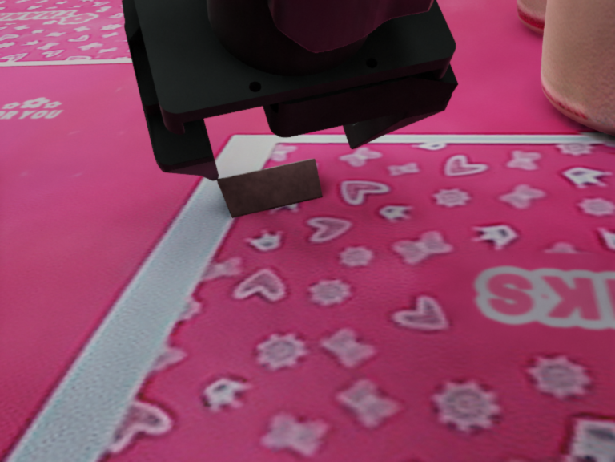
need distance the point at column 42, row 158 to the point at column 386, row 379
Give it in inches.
About 10 inches.
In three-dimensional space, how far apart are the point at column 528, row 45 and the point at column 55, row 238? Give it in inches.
About 13 inches.
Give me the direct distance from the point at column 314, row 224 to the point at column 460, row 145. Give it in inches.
About 4 inches.
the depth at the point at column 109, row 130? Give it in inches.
About 16 inches.
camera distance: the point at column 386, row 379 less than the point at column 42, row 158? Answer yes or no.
Yes.
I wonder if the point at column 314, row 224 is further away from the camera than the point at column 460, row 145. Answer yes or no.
No.
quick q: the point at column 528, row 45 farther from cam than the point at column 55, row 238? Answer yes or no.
Yes.
